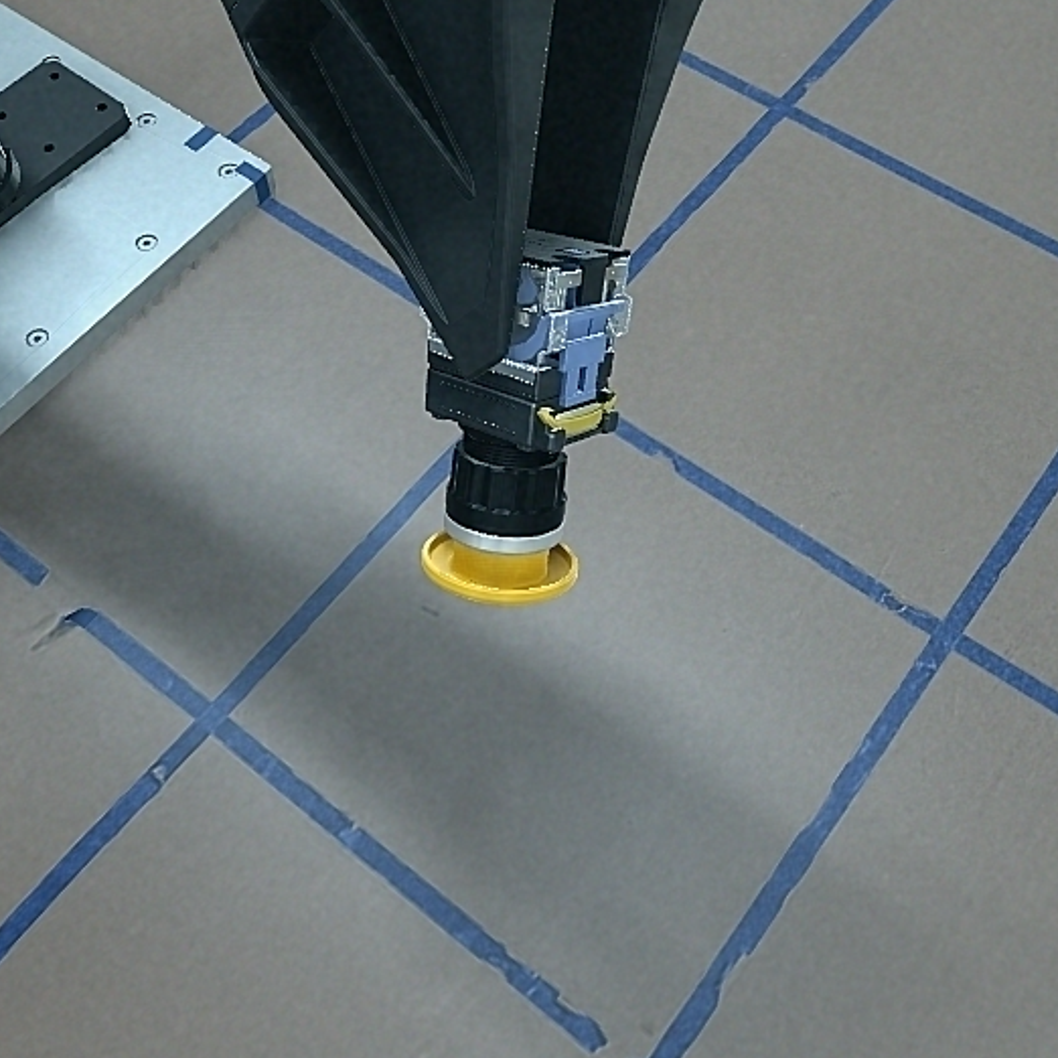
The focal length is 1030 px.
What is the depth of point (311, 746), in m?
0.459
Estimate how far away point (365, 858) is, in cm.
43.9
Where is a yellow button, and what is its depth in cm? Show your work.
Pixel: (586, 300)
Endpoints: (491, 603), (535, 229)
Apparent size = √((535 - 491)² + (603 - 229)²) = 377 px
True size ≈ 8.2 cm
Depth = focal length · true size / apparent size = 1030 · 8.2 / 377 = 22.4 cm
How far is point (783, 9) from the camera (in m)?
0.643
